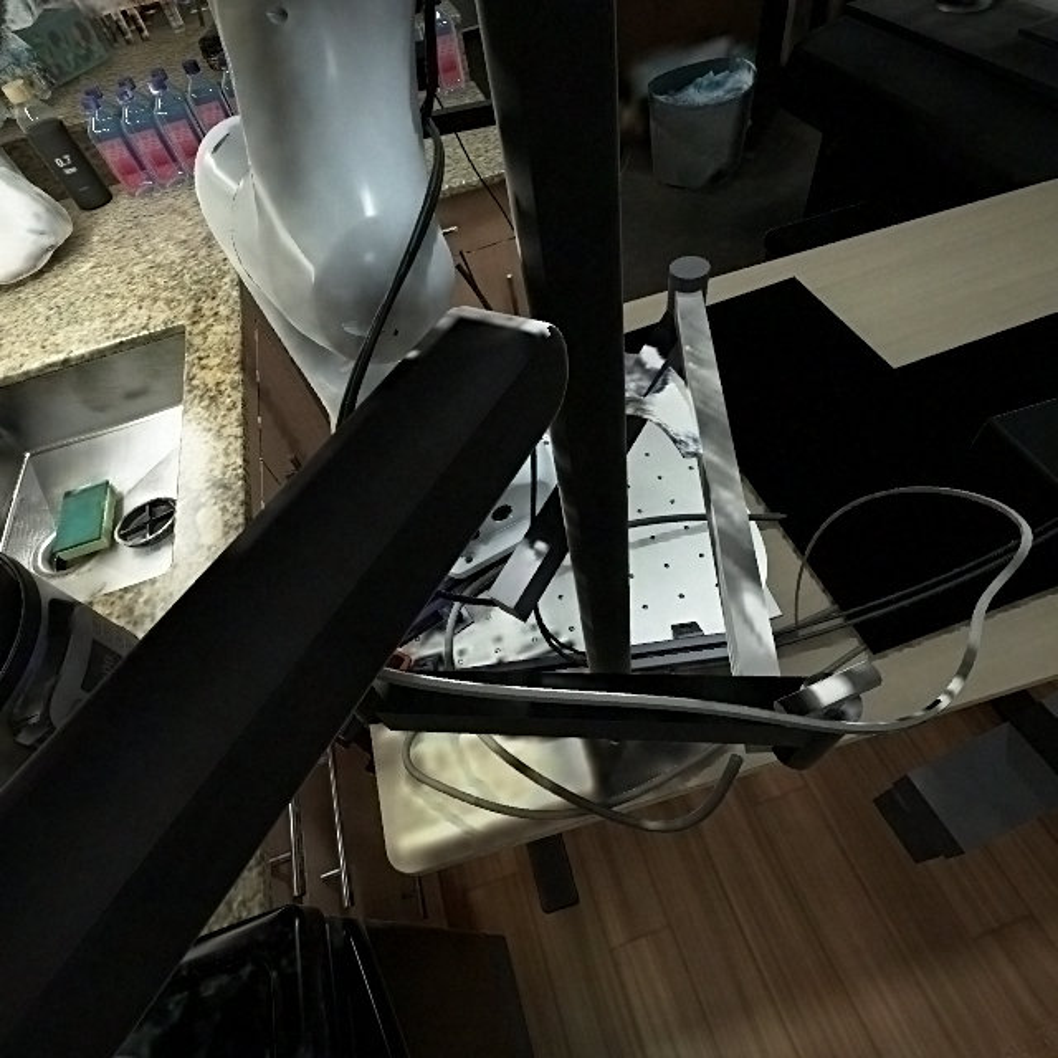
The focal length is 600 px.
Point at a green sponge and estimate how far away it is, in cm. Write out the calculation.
Position in the image: (90, 516)
Opposite edges: (59, 516), (112, 523)
Span in the image = sqrt((112 - 59)**2 + (523 - 516)**2) = 53 px
Real span ~ 8.4 cm
Depth = focal length * real span / span in the image = 600 * 8.4 / 53 = 95.1 cm
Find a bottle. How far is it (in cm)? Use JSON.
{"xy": [53, 149], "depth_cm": 120.0}
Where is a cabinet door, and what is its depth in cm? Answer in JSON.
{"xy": [281, 422], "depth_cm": 112.4}
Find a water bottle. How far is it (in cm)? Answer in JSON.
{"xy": [104, 141], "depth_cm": 121.0}
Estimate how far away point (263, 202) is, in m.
0.34
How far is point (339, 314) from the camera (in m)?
0.34
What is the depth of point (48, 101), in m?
1.36
